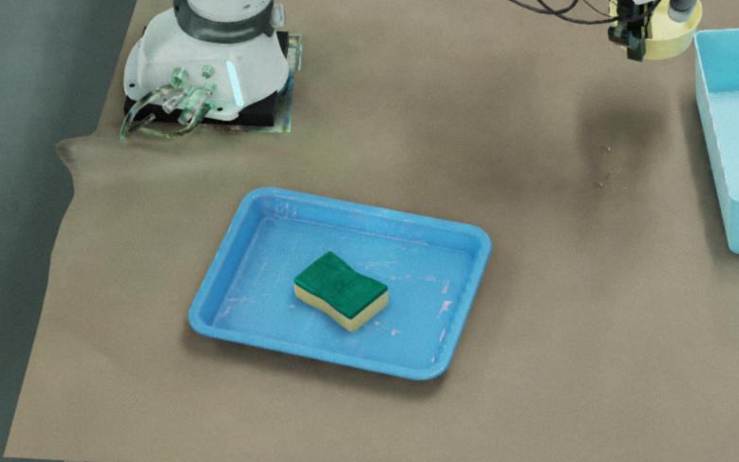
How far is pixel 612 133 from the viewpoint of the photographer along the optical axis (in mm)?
3105

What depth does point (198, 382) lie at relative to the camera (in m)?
2.821

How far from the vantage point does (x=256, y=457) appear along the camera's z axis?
2.736 metres

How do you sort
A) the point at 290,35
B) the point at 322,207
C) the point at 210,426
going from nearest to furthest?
the point at 210,426 → the point at 322,207 → the point at 290,35

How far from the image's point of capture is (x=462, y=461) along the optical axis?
272.1 cm

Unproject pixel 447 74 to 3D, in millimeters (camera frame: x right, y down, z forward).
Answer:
(108, -215, 3199)

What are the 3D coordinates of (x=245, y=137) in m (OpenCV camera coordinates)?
(-0.166, -0.126, 3.124)

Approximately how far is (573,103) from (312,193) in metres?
0.385

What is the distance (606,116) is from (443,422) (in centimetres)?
57.5

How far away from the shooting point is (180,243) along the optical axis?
2.988 metres

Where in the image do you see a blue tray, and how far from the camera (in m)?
(248, 285), 2.928 m

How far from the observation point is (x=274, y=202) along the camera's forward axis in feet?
9.853

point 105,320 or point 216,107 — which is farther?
point 216,107

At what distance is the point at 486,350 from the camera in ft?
9.324

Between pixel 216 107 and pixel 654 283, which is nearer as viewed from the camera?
pixel 654 283

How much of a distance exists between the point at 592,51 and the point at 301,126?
0.422 m

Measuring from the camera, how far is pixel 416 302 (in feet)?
9.505

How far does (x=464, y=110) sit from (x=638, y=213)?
0.299 metres
